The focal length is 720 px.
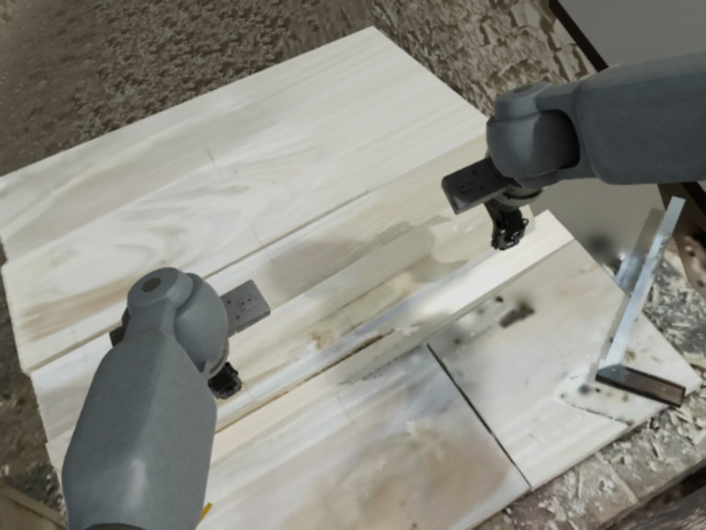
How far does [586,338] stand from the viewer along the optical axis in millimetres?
982

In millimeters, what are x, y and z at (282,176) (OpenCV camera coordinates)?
(-119, -150, 1222)

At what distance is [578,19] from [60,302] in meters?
1.104

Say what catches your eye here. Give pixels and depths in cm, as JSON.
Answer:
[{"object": "long narrow pale wooden strip", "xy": [291, 325], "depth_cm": 102.2}, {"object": "try square", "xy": [665, 391], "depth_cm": 90.7}]

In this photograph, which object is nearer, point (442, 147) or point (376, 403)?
point (376, 403)

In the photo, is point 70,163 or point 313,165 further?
point 70,163

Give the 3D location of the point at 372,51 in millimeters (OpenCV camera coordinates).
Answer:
(37, -400, 1358)

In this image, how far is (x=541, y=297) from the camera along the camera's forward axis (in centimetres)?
102.8

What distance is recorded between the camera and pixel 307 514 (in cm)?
91.5

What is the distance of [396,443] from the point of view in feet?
3.104

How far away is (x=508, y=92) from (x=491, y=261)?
0.396 m

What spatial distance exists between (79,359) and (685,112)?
0.886m

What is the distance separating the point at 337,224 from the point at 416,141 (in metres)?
0.207

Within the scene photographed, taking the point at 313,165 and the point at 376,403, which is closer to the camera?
the point at 376,403

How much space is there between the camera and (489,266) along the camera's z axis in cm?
107.2

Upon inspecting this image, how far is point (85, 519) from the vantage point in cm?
47.4

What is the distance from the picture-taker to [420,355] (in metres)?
1.010

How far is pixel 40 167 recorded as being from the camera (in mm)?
1341
